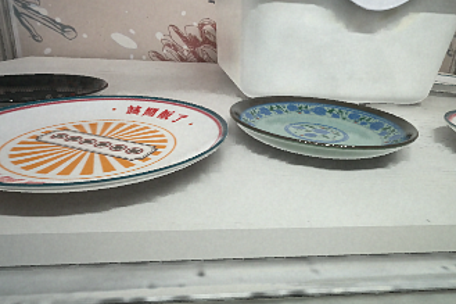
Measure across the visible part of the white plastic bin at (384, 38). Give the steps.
True size ≈ 34.0 cm
Opposite edges: (216, 28), (450, 43)
Size in pixels = √((450 − 216)² + (43 − 28)²) = 234 px
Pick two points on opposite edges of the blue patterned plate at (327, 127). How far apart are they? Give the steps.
True size ≈ 13.2 cm
Opposite edges: (230, 116), (417, 139)
Size in pixels = √((417 − 230)² + (139 − 116)²) = 188 px
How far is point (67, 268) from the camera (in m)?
0.133
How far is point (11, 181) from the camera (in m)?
0.147
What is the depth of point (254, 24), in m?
0.336
